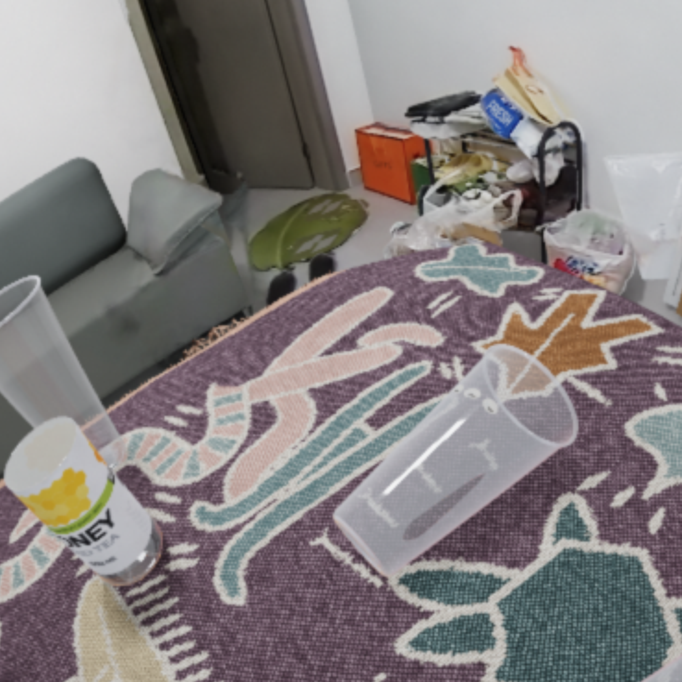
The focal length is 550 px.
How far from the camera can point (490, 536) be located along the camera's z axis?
0.30 m

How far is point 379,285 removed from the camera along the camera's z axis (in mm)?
560

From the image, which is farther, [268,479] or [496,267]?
[496,267]

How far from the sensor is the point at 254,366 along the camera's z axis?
19.60 inches

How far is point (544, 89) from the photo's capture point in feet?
5.27

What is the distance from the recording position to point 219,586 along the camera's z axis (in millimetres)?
319

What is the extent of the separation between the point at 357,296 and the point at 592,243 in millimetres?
1289

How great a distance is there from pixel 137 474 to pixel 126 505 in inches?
4.22

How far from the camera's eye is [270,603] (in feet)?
0.99

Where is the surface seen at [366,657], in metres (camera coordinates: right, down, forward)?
(0.011, 0.169, 0.259)

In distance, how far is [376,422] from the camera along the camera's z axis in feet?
1.31

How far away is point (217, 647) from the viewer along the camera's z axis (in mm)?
285

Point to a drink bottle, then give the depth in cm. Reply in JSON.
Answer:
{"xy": [45, 464], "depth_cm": 32.4}

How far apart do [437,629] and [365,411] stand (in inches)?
7.28

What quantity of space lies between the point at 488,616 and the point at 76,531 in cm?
25.0

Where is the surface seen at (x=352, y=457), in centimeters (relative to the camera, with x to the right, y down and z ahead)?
(0.8, 8.2, 37.8)

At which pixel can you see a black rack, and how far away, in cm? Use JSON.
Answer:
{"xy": [542, 194], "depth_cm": 167.3}

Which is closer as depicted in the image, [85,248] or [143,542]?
[143,542]

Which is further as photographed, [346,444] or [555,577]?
[346,444]
